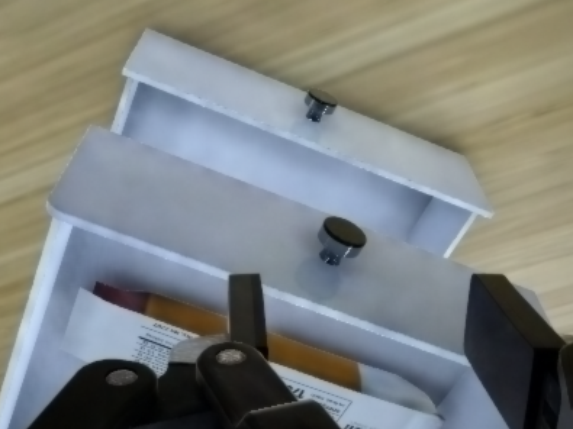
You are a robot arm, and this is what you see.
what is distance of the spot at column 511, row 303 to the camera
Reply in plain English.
The range from the camera to the spot at column 511, row 303 is 0.151 metres.
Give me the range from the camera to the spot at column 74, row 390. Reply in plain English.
Looking through the camera, the spot at column 74, row 390 is about 0.107 metres away.
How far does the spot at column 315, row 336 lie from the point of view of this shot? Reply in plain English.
The spot at column 315, row 336 has a depth from the camera of 0.255 metres.
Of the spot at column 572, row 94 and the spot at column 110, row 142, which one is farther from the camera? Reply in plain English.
Given the spot at column 110, row 142 and the spot at column 572, row 94, the farther one from the lens is the spot at column 572, row 94.
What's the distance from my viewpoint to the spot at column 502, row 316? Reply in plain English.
The spot at column 502, row 316 sits 0.147 metres from the camera.
